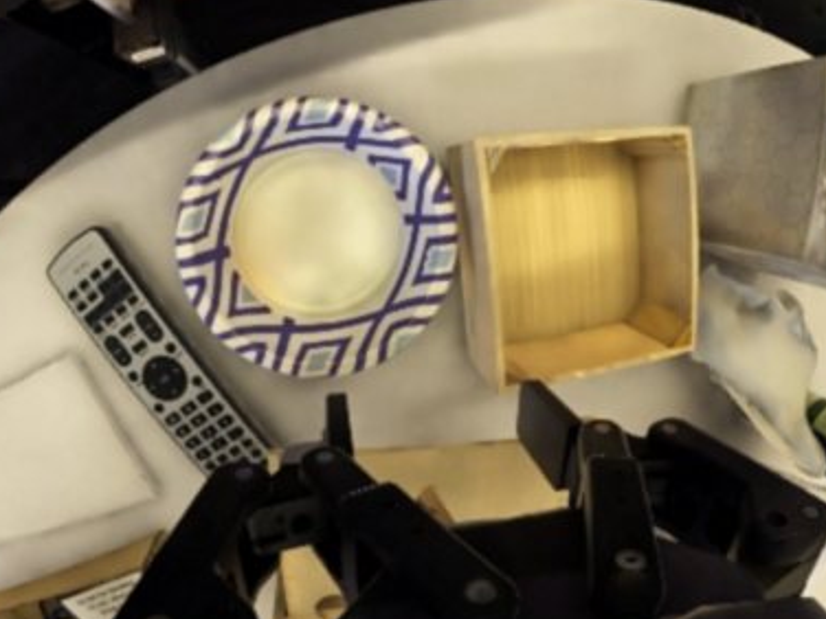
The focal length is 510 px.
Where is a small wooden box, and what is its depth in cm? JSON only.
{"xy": [589, 295], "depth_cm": 31.3}
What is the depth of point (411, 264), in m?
0.288
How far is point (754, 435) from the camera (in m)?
0.356
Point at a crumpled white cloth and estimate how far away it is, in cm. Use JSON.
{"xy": [763, 334], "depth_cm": 26.0}
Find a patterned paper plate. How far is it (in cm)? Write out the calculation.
Pixel: (315, 238)
Edges: (176, 237), (458, 237)
Size in the image = 458 − 176 = 282 px
Real size ≈ 14.9 cm
Depth = focal length × real size / size in the image = 510 × 14.9 / 282 = 26.9 cm
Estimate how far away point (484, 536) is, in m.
0.087
